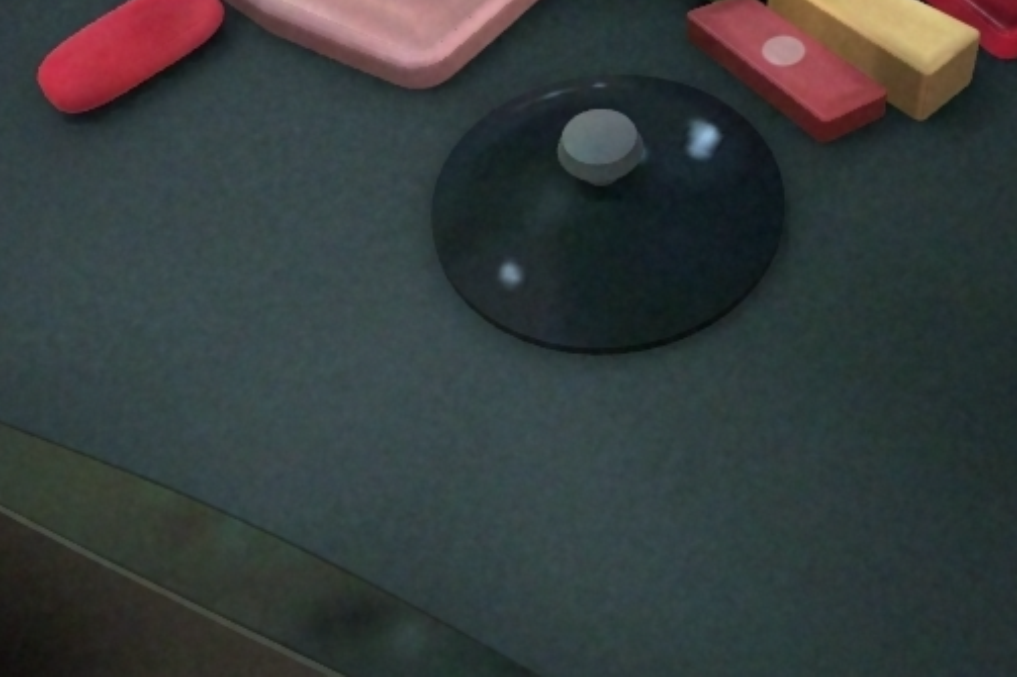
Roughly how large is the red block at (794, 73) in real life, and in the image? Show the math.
Physical span ≈ 7.6 cm
Edges: (701, 7), (865, 124)
Apparent span = √((865 − 701)² + (124 − 7)²) = 201 px
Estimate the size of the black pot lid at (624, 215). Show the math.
Physical span ≈ 11.9 cm
Edges: (430, 215), (784, 215)
Apparent span = 784 − 430 = 354 px
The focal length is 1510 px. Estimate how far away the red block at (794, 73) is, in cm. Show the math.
Distance from the camera = focal length × physical span ÷ apparent span = 1510 × 7.6 ÷ 201 = 57.1 cm
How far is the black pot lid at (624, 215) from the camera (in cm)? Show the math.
Distance from the camera = focal length × physical span ÷ apparent span = 1510 × 11.9 ÷ 354 = 50.8 cm
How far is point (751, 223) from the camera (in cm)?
49.6
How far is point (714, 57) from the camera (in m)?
0.55
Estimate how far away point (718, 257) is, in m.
0.49
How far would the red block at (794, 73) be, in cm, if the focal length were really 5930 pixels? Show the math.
Distance from the camera = focal length × physical span ÷ apparent span = 5930 × 7.6 ÷ 201 = 224.2 cm
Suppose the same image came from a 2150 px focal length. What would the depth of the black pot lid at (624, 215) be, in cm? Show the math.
Distance from the camera = focal length × physical span ÷ apparent span = 2150 × 11.9 ÷ 354 = 72.3 cm
